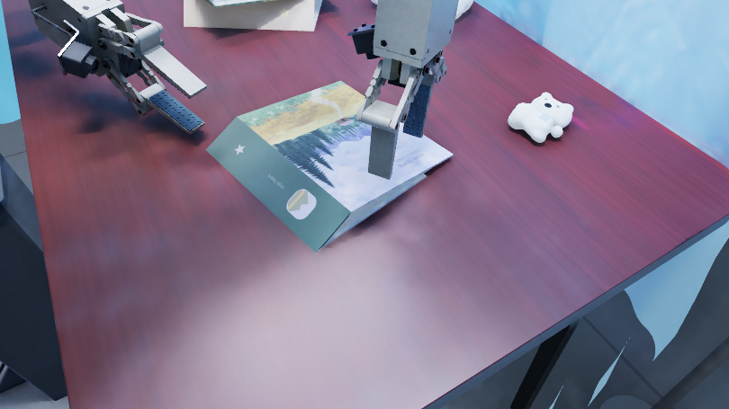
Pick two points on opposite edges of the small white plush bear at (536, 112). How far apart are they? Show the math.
Real size: about 5.8 cm
Opposite edges: (519, 103), (562, 128)
Size in pixels = sqrt((562 - 519)^2 + (128 - 103)^2) = 50 px
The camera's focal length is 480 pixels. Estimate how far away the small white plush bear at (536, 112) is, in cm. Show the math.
Distance from the camera = focal length * real size / size in pixels = 480 * 5.8 / 50 = 55.7 cm
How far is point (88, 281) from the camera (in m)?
0.389
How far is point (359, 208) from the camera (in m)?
0.434
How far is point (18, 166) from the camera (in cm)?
149.0
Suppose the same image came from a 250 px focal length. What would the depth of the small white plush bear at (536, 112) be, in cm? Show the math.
Distance from the camera = focal length * real size / size in pixels = 250 * 5.8 / 50 = 29.0 cm
